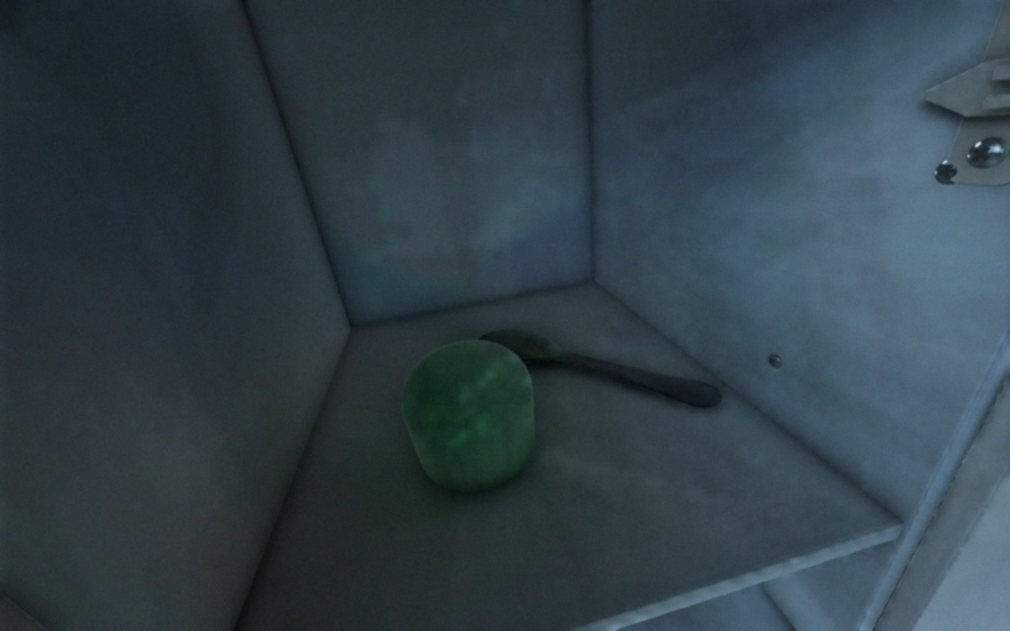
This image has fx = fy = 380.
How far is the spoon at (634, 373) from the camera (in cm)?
24.6
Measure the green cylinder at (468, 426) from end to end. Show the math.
Actual size ≈ 6.7 cm
Edge pixels: (464, 341), (471, 490)
Size in the image = √((471 − 464)² + (490 − 341)²) = 149 px
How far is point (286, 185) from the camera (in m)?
0.260
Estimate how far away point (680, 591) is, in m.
0.124
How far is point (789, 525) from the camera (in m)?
0.138
